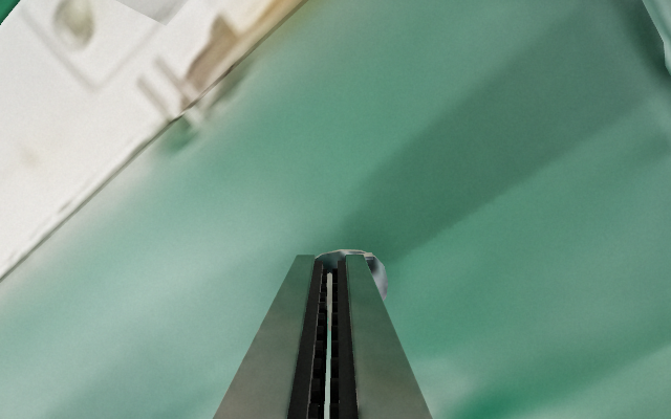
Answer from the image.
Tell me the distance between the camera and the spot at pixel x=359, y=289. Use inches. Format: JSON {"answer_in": 2}
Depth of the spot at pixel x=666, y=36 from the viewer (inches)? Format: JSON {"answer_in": 3}
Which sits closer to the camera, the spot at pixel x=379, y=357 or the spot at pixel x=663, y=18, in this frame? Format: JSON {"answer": "spot at pixel x=379, y=357"}
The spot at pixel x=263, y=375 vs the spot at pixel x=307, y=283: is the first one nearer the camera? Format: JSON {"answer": true}
